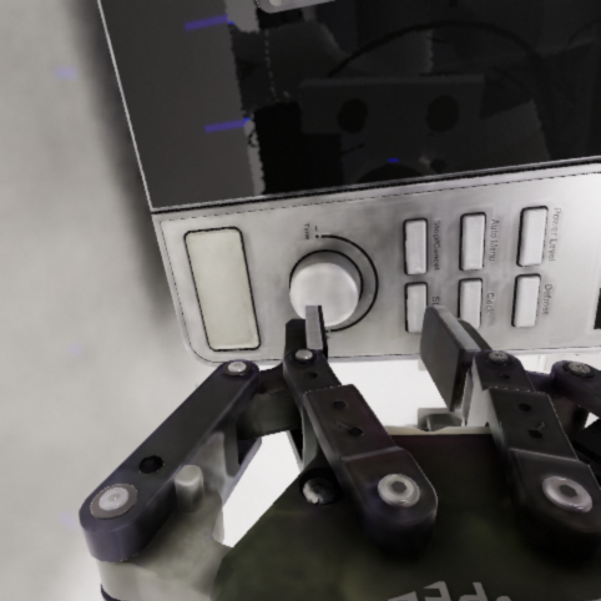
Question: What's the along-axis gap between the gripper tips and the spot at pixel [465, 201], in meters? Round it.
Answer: 0.02 metres

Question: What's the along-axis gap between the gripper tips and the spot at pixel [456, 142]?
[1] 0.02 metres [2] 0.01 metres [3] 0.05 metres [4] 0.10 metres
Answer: 1

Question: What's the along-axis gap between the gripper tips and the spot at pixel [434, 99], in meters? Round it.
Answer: 0.02 metres

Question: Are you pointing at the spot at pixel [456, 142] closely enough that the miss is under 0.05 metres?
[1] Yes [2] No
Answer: 2

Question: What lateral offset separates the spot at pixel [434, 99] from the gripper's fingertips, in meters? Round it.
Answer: Right by 0.02 metres

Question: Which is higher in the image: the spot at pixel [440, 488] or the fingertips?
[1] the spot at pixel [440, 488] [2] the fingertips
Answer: 2

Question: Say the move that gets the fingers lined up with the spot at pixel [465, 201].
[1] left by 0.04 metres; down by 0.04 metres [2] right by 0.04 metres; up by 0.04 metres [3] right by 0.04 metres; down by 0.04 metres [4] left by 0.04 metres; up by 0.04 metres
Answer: 2

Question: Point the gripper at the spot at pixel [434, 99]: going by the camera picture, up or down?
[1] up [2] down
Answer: 1

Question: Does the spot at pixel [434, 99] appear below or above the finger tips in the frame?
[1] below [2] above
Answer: 2

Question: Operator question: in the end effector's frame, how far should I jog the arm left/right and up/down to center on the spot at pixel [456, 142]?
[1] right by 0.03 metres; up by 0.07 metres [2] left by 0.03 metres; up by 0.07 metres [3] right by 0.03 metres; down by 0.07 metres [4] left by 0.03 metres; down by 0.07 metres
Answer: 1

